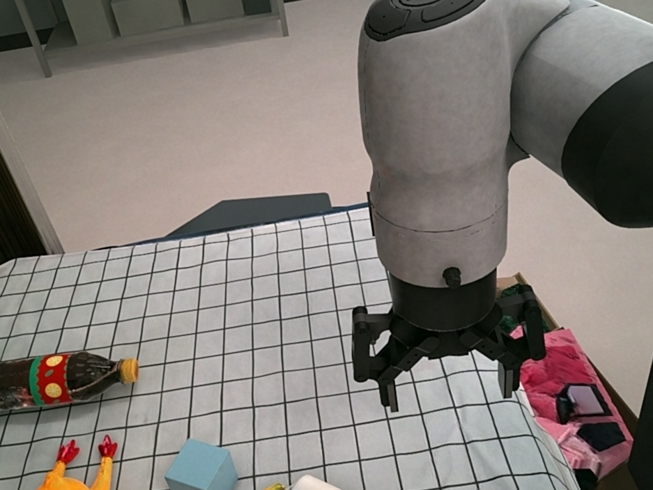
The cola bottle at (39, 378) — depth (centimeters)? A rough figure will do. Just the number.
84
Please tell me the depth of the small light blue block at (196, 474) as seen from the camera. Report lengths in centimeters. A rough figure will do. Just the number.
72
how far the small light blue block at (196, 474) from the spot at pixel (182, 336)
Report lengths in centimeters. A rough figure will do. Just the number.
26
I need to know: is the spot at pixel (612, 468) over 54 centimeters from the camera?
Yes.
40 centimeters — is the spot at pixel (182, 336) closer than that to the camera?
No.
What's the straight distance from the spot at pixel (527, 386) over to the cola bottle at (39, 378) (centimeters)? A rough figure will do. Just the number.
84
